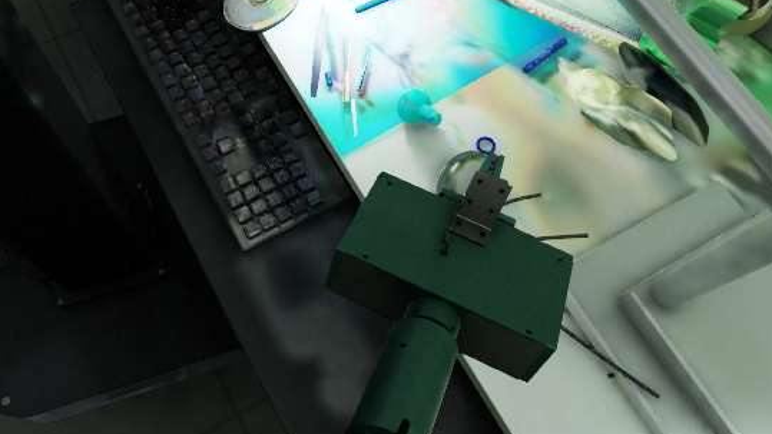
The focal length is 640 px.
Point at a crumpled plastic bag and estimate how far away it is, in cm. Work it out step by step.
Location: (590, 95)
Opposite edges: (604, 133), (628, 85)
Size in pixels = √((628 - 604)² + (133 - 85)²) = 54 px
Real size ≈ 5.6 cm
Depth = focal length · real size / size in pixels = 640 · 5.6 / 54 = 66.4 cm
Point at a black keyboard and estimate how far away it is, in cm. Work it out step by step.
Location: (232, 105)
Opposite edges: (167, 111), (267, 57)
Size in pixels = √((267 - 167)² + (111 - 57)²) = 114 px
Real size ≈ 16.1 cm
Depth = focal length · real size / size in pixels = 640 · 16.1 / 114 = 90.4 cm
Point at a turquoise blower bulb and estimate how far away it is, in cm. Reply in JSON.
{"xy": [413, 111], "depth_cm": 66.9}
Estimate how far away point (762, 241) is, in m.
0.445
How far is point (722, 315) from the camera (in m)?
0.587
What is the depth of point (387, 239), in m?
0.423
